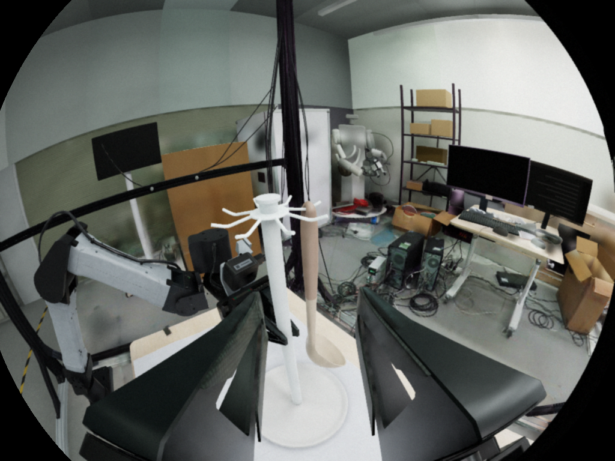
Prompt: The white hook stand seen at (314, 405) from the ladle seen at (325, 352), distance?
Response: Looks like 137 millimetres.

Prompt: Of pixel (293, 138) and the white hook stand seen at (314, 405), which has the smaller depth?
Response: The white hook stand seen at (314, 405), by the look of it.

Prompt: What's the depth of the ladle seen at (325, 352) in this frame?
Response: I'd say 376 millimetres.

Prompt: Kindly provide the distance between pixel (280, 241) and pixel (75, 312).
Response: Just about 431 millimetres.

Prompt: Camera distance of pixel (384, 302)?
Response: It's 77 millimetres away.

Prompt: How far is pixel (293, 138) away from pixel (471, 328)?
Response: Just about 1723 millimetres.

